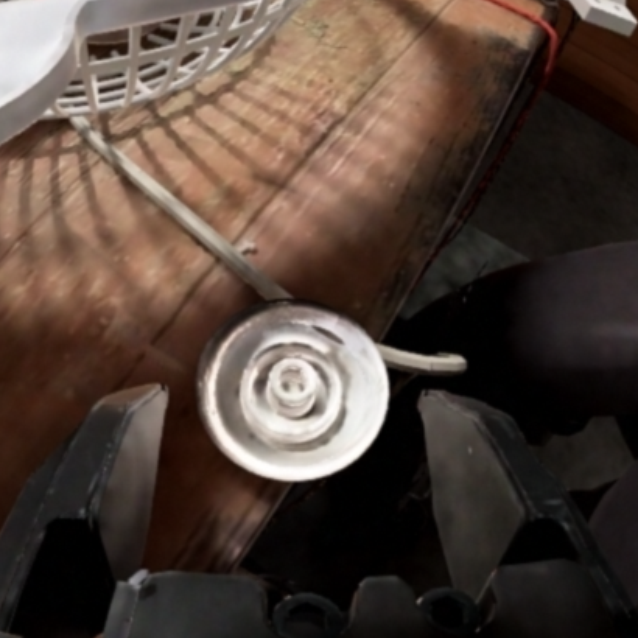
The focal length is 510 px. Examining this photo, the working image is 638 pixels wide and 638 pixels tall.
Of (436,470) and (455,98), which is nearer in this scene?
(436,470)

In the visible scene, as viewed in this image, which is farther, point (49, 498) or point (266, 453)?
point (266, 453)

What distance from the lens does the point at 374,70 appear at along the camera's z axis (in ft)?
0.65

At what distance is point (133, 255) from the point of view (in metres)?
0.14

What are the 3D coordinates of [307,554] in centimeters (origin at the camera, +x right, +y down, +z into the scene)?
(-1.1, 35.9, 71.7)

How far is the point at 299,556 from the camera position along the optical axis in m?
0.71

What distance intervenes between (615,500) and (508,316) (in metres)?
0.12

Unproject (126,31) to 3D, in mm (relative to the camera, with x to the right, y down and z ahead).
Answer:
(-79, -127, 186)

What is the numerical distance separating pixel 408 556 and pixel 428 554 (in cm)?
3.5

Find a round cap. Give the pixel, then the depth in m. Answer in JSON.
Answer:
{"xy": [276, 400], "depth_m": 0.116}

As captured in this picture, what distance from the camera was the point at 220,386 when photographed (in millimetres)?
122

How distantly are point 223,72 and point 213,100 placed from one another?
20 mm

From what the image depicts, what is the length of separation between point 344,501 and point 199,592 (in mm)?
781

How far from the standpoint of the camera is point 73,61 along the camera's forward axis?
2.60 inches

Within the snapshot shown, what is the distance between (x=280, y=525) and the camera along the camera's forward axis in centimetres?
73.4

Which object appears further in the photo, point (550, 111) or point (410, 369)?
point (550, 111)

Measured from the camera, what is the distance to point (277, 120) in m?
0.18

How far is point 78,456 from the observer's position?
64mm
